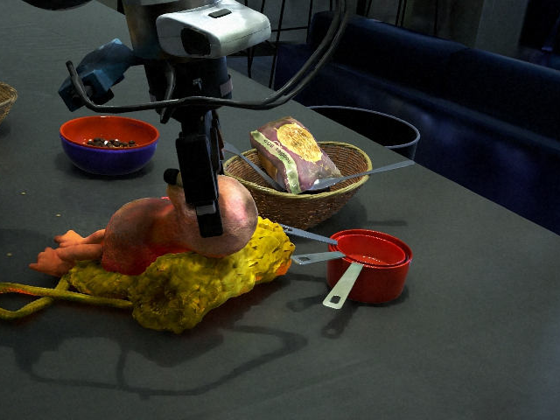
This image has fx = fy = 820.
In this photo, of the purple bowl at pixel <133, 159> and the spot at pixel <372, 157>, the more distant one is the spot at pixel <372, 157>.
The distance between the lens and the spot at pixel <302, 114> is 149.6 centimeters.
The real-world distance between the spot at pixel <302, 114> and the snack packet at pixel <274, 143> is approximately 41.5 centimeters.
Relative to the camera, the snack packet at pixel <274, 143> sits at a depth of 109.3 centimeters.
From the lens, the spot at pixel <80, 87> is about 64.8 centimeters away.
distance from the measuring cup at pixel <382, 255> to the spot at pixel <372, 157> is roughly 40.5 centimeters
